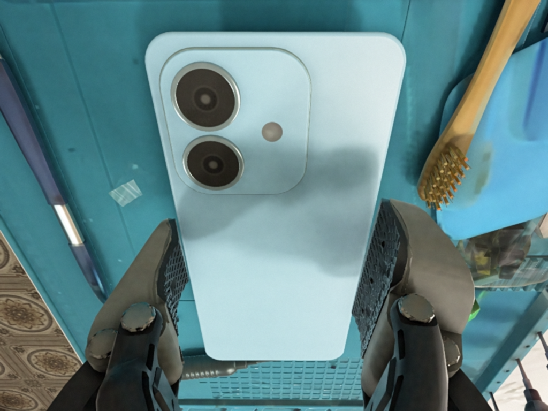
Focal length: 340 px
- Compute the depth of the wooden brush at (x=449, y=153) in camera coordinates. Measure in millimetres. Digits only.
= 129
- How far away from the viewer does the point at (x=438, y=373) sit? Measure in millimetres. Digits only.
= 66
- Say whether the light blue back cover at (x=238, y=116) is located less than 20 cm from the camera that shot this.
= yes
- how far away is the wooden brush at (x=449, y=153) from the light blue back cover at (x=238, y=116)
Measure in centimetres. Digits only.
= 8.2
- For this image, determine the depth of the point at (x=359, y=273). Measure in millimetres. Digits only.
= 147
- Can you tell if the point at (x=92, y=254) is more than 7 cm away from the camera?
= yes
